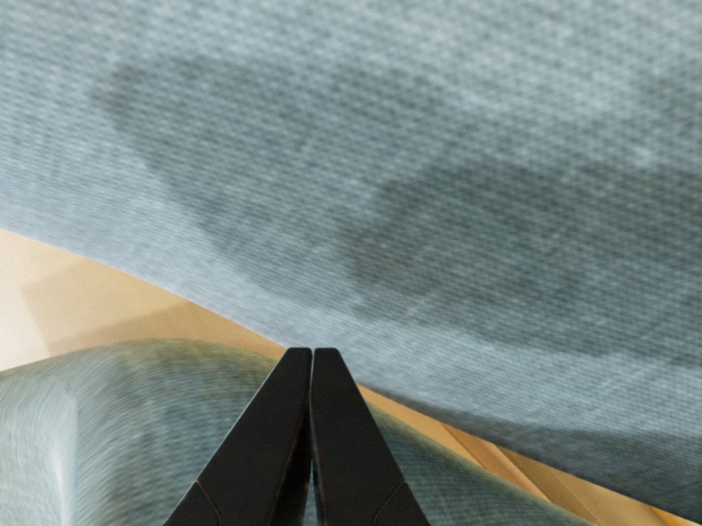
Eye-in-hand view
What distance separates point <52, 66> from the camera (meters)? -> 0.103
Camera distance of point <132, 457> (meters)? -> 0.187
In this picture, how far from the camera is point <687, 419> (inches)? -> 6.3
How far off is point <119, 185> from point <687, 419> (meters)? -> 0.130
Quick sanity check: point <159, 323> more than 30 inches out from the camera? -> No.
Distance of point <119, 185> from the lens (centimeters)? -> 12.8
